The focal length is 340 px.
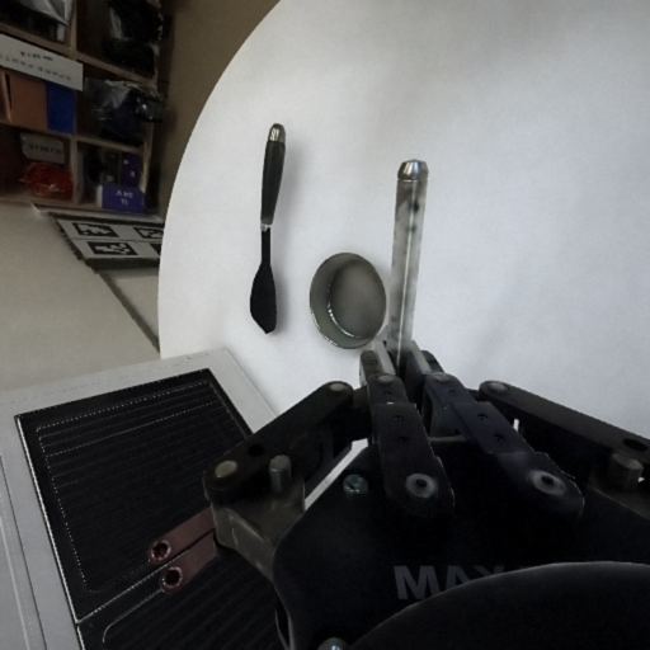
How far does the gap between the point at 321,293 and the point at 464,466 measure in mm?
293

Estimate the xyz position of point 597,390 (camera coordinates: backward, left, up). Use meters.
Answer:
(-0.229, -0.185, -0.044)

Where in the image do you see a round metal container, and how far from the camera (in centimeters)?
[351, 323], 35.7 centimeters

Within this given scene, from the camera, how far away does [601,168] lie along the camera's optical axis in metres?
0.213

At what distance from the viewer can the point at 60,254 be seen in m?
1.418

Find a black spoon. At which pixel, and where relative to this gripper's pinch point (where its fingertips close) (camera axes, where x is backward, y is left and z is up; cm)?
(265, 298), offset (-25.4, 10.7, 5.1)

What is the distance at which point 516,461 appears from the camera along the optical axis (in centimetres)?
7.5

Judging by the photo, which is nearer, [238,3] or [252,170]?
[252,170]

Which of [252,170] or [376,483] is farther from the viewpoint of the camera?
[252,170]

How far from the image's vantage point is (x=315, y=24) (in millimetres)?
342

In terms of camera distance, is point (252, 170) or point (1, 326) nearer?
point (252, 170)

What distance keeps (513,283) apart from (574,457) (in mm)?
185

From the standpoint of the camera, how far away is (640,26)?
19.4 centimetres

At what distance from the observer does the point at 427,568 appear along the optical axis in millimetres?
61

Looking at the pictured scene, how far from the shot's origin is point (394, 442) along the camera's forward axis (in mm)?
85

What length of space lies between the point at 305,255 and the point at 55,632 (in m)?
0.371

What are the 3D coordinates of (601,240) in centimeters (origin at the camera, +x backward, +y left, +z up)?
(-21.7, -17.8, 5.5)

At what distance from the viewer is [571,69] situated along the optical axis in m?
0.216
